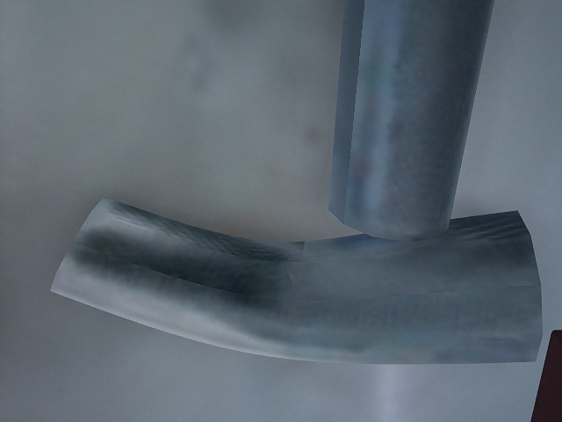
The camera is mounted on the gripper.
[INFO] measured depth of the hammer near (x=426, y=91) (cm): 14.6
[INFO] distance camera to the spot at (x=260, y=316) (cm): 17.3
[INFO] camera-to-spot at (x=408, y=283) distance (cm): 16.5
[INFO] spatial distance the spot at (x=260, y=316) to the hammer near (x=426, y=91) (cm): 7.0
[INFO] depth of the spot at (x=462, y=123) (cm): 15.5
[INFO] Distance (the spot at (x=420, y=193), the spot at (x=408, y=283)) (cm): 2.3
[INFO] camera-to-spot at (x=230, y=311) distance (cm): 17.4
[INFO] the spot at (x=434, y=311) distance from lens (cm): 16.4
